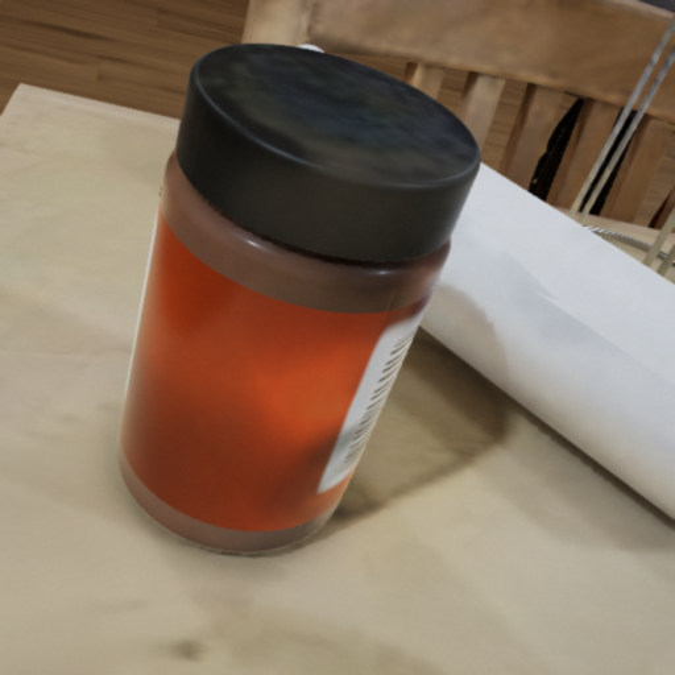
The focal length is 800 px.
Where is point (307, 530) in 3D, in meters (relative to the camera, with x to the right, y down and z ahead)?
(-0.009, 0.058, 0.242)

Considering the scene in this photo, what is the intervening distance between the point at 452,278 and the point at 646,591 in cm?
13.0

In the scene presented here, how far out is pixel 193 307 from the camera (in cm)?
19.0

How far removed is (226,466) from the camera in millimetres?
212

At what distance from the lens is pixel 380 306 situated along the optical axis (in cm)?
18.6

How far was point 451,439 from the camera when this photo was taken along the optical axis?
12.10 inches

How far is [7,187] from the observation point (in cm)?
35.2

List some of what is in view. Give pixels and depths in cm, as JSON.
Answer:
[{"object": "paper towel holder", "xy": [576, 206], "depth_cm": 47.1}]

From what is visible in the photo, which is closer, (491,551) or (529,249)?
(491,551)

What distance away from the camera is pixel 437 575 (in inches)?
10.01

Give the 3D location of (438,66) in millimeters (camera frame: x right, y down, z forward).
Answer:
(64, -173, 510)

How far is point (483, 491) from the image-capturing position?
29.0 centimetres

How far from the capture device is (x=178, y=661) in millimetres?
208

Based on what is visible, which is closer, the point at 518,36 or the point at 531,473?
the point at 531,473

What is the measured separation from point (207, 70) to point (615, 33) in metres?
0.424

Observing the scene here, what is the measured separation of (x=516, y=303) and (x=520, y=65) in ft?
0.939

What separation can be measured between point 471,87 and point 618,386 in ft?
1.032

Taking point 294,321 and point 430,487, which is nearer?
point 294,321
